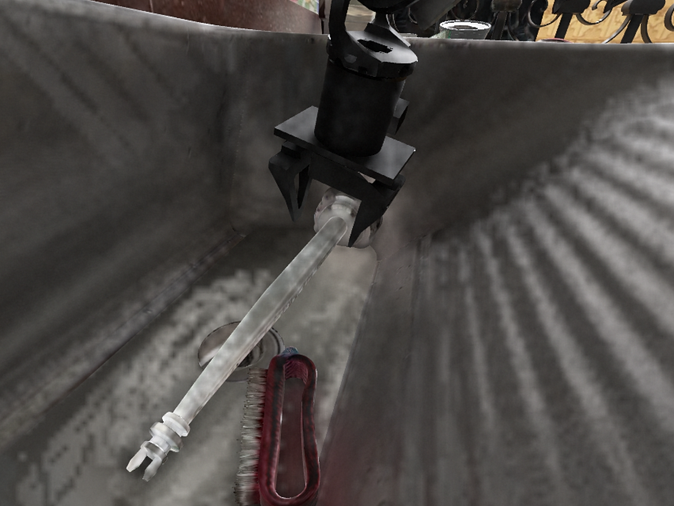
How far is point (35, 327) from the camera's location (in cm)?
19.9

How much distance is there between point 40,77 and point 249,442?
24.1 cm

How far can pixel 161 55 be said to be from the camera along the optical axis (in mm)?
275

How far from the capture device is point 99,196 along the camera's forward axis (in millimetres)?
234

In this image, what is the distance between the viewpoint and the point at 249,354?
0.886ft

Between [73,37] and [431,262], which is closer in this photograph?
[73,37]

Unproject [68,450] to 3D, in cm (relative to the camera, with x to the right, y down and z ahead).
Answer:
(-15.5, 11.4, 17.3)

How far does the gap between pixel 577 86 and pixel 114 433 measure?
0.481 m

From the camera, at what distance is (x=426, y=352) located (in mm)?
212

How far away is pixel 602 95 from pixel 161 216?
421mm

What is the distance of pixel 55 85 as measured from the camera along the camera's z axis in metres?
0.195

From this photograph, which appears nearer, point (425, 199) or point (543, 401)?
point (543, 401)

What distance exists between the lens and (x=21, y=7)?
0.174m

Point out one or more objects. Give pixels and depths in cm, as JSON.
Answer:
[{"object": "red nail brush", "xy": [263, 475], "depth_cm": 15.6}, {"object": "grey utensil", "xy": [340, 219], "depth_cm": 38.6}]

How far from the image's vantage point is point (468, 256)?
28.0 cm

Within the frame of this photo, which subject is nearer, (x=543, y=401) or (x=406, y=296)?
(x=543, y=401)

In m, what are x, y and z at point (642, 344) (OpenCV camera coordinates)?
(0.119, 0.037, 0.138)

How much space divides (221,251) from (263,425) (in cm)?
24.7
